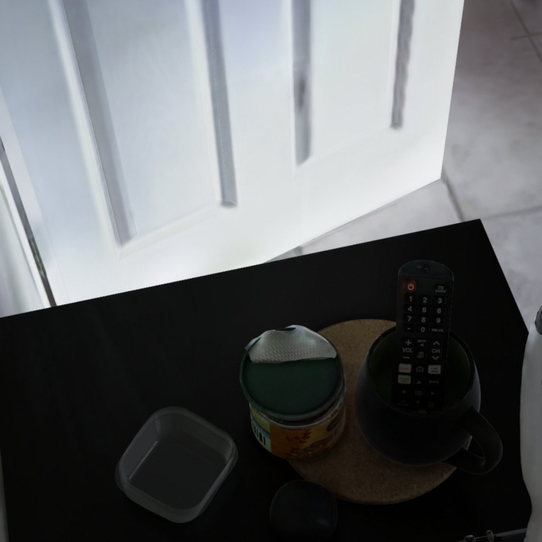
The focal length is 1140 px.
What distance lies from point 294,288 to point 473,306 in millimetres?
174

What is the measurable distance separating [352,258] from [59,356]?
0.988 feet

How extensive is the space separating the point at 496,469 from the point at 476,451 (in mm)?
24

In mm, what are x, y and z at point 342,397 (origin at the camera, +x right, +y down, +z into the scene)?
(61, 107, 963)

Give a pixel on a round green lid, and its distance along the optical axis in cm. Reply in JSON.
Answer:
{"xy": [319, 384], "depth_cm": 96.5}

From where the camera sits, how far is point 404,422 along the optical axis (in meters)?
0.90

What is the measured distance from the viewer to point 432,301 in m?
0.91

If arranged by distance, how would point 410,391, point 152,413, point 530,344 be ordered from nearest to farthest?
1. point 530,344
2. point 410,391
3. point 152,413

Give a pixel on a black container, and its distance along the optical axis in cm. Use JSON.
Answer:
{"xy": [431, 442], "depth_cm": 91.6}

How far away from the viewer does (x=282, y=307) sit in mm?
1100

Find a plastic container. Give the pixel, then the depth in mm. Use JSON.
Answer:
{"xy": [184, 448], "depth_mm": 1014}

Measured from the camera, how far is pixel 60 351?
42.53 inches

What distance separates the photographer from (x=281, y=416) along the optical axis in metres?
0.94

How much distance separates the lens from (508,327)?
1077mm

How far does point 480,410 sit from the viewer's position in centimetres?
102.7

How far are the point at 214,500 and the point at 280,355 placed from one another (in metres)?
0.14

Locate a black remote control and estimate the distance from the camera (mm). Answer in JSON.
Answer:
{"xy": [426, 311], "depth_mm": 912}

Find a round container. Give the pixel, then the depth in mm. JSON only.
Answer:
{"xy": [321, 431], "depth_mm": 960}

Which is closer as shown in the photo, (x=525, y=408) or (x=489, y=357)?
(x=525, y=408)

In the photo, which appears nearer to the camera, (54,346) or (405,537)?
(405,537)

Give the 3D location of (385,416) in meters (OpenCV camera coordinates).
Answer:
(0.091, 0.116, 0.910)

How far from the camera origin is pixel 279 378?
0.97 m
